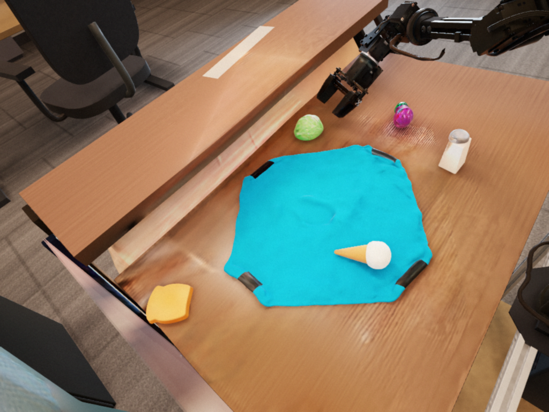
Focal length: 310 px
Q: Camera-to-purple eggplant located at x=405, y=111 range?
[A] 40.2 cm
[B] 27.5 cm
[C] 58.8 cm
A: C
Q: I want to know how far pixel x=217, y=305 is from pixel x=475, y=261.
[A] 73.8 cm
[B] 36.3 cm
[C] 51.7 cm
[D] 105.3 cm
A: B
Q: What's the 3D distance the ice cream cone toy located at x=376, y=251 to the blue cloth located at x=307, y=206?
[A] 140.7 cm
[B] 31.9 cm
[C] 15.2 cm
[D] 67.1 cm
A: C
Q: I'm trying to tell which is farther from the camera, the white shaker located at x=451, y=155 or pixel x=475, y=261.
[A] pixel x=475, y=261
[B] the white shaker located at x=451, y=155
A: B
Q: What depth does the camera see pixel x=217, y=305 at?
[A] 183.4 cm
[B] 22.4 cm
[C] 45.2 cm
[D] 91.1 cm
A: C
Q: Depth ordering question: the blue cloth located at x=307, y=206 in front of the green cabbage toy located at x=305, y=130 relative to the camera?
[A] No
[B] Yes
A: B
